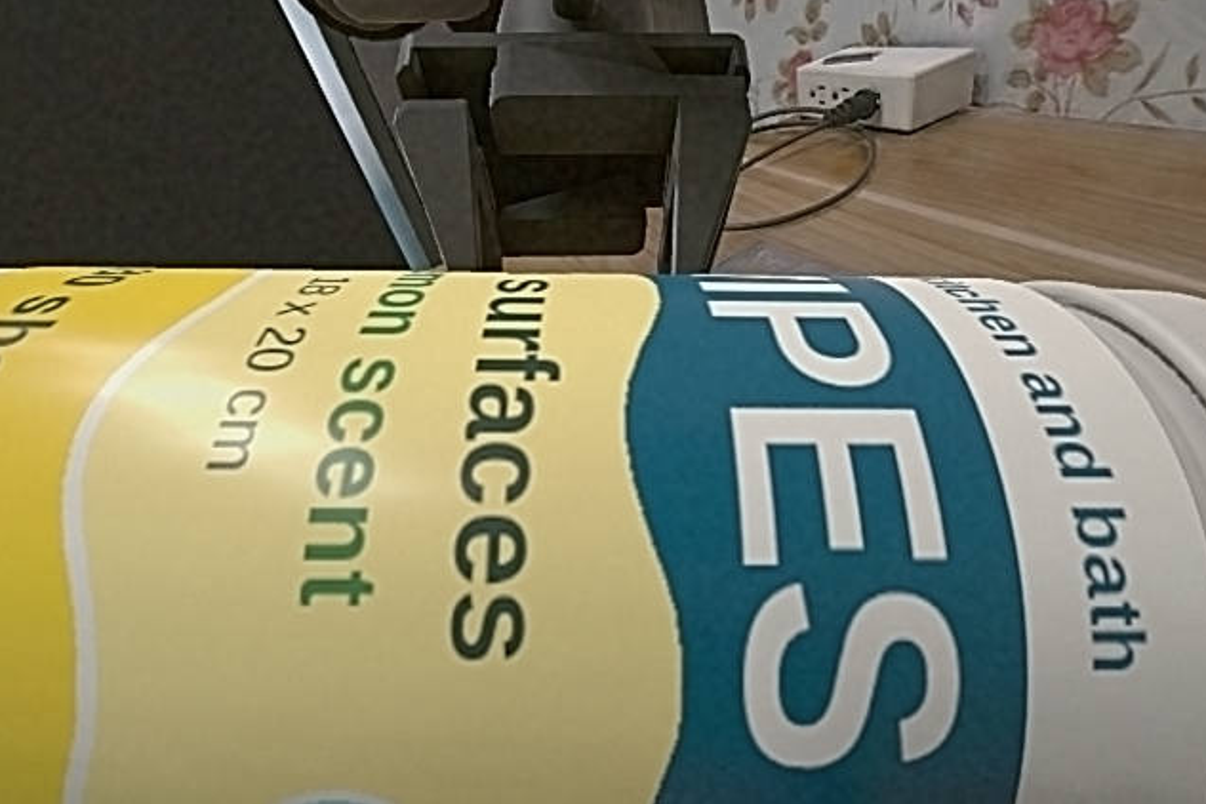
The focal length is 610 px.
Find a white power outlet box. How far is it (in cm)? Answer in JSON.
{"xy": [904, 96], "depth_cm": 49.9}
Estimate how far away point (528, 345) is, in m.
0.081
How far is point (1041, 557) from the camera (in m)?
0.069
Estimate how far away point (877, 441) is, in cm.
7.3
